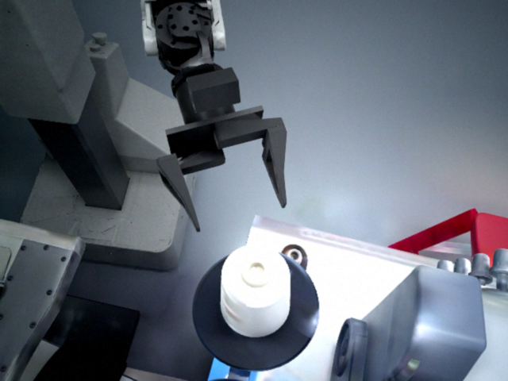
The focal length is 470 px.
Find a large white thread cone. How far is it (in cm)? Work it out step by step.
Position in the image: (264, 277)
Edge pixels: (220, 290), (290, 290)
Size in the image = 290 - 220 = 70 px
Real size ≈ 6.4 cm
Depth = focal length × real size / size in the image = 470 × 6.4 / 70 = 43.0 cm
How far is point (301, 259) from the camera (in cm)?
75.0
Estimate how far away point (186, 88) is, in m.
0.492
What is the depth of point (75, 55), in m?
0.981
